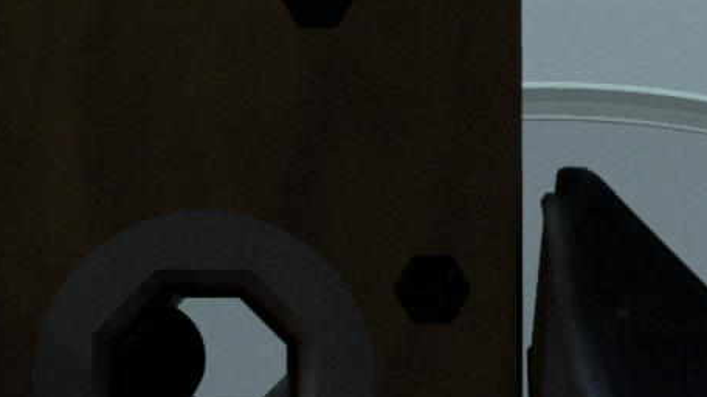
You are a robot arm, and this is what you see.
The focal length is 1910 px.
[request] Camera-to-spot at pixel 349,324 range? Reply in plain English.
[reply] Roughly 84 mm from the viewpoint.
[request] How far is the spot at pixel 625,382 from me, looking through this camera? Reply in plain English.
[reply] Depth: 70 mm.
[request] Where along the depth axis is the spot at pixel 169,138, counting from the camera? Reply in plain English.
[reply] Looks like 84 mm.
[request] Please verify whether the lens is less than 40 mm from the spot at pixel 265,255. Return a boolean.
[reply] false
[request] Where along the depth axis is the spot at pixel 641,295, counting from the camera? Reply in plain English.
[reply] 76 mm from the camera.
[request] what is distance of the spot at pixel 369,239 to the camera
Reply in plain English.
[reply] Around 84 mm.
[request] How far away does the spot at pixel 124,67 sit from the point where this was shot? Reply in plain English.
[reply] Depth: 84 mm.
